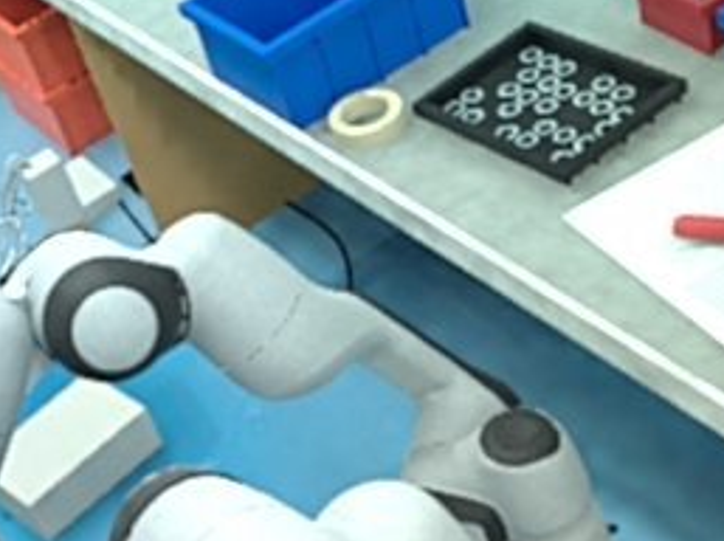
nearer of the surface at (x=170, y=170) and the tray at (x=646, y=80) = tray at (x=646, y=80)
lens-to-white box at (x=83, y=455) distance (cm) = 199
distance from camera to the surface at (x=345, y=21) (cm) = 167
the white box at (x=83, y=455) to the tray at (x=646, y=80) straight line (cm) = 85
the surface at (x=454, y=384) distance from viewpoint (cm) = 152
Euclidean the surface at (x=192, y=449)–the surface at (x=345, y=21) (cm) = 66
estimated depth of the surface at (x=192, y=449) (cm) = 206
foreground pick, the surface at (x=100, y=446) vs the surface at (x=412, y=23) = surface at (x=412, y=23)
